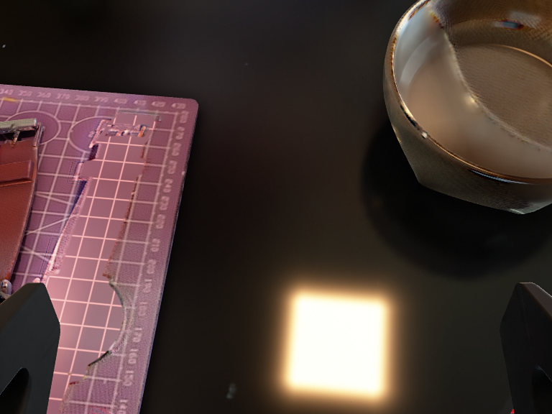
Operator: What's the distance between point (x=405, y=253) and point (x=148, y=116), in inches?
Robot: 5.5 inches
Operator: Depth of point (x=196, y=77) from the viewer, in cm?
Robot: 30.7 centimeters
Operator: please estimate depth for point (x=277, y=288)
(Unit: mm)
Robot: 254 millimeters
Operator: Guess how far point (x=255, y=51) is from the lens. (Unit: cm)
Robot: 31.4 centimeters
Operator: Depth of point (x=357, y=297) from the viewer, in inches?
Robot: 9.9 inches
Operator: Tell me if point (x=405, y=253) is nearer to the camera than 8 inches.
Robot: no
